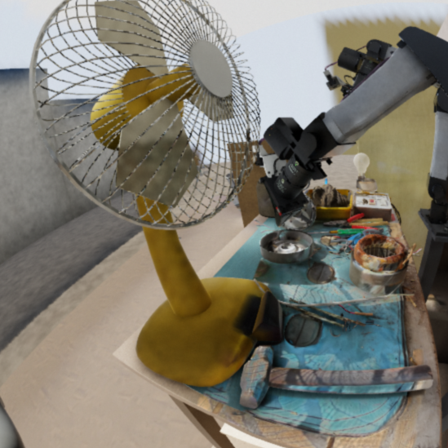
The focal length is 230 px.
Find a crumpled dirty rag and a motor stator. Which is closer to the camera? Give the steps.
Crumpled dirty rag: pixel (325, 197), depth ≈ 70.3 cm
Motor stator: pixel (370, 266), depth ≈ 37.7 cm
Compare the depths: 37.7 < 70.3
Closer: motor stator
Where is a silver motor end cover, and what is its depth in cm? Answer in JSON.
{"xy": [291, 239], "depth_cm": 62.7}
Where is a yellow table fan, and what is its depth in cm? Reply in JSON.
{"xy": [197, 320], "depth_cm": 33.1}
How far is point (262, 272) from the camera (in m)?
0.51
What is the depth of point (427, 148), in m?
0.73
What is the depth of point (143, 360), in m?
0.30
